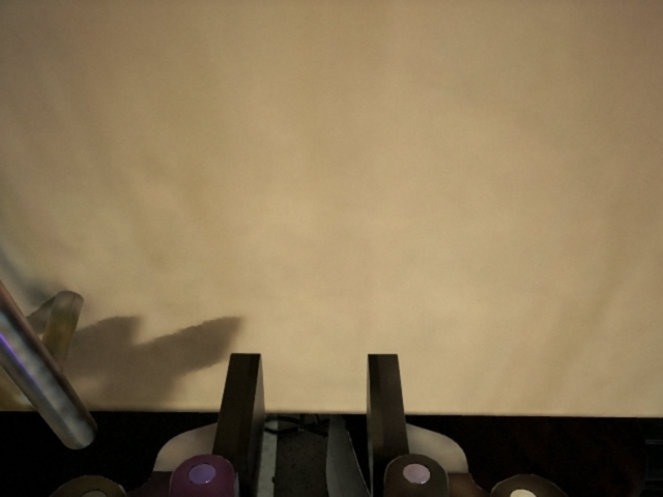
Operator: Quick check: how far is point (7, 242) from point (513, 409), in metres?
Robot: That's roughly 0.203m.
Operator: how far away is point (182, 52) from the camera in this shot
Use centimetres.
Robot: Somewhere near 14.7cm.
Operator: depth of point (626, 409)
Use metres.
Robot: It's 0.283m away.
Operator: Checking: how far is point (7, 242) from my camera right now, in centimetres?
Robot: 20.1cm from the camera.
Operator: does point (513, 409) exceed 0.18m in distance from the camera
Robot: Yes
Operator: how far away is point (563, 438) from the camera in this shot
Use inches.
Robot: That's 23.2in.
